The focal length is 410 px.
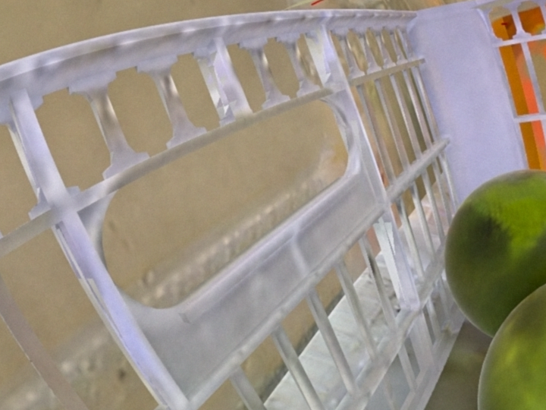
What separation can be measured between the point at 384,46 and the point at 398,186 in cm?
5.4

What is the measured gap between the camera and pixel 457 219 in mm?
126

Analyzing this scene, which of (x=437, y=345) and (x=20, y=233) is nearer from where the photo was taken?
(x=20, y=233)

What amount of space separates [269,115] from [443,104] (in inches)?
4.38

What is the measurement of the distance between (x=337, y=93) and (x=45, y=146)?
80 millimetres

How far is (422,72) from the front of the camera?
0.543 ft

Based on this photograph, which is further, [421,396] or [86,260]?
[421,396]

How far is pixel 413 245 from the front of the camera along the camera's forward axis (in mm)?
132

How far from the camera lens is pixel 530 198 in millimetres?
104

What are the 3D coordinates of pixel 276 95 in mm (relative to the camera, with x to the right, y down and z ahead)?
(0, -25, 93)

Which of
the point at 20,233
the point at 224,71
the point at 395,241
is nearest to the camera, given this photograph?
the point at 20,233

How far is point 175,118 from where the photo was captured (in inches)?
2.84

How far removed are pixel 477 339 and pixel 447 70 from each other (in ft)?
0.376

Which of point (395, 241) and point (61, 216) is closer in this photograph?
point (61, 216)

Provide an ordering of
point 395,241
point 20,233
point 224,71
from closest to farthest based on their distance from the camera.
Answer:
point 20,233 < point 224,71 < point 395,241

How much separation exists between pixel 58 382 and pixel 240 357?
0.108 feet

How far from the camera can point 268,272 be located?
3.24 inches

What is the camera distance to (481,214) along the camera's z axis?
11.3 cm

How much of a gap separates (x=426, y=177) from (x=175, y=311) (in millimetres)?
115

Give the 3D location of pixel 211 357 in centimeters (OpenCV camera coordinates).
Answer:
(-1.1, 2.7, 6.9)

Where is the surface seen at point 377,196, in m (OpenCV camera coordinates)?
(0.030, -0.003, 0.117)

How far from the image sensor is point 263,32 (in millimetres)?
90

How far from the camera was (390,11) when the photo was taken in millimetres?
136
